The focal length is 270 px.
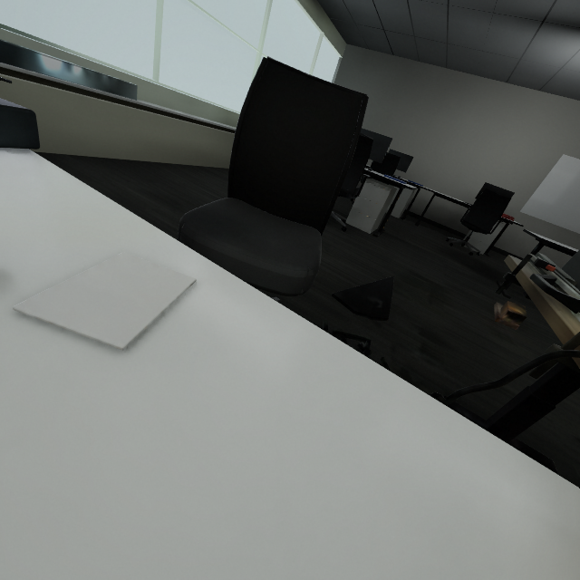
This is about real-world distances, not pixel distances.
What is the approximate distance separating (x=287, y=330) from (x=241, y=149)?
3.605ft

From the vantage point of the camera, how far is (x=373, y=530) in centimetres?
12.0

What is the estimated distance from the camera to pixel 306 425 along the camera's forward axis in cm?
15.4

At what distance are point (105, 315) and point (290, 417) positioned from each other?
132 millimetres

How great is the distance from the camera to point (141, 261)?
0.232 m

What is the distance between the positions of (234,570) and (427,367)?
170.5 cm

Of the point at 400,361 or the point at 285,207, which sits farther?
the point at 400,361

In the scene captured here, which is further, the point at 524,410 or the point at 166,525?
the point at 524,410

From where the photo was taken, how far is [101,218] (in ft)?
0.916

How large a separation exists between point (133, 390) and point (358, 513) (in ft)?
0.414

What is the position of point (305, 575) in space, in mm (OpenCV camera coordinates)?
(6, 109, 101)

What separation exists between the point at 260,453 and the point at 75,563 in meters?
0.072

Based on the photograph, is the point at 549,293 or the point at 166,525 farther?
the point at 549,293

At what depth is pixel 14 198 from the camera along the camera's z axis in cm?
26.0

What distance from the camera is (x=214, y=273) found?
25.9 centimetres

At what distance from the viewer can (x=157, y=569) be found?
0.091 m

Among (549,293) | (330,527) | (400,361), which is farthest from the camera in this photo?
(400,361)

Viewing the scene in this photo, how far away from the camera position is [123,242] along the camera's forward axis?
25.4 cm

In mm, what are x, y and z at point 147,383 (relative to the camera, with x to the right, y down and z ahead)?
(-78, 51, 145)

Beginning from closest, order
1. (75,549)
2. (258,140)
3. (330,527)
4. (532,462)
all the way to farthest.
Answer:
(75,549) < (330,527) < (532,462) < (258,140)

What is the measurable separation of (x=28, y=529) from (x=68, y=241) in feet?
0.695

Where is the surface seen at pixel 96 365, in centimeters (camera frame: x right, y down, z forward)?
(-10.5, 4.1, 14.4)

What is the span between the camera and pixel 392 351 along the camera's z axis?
1.579 m
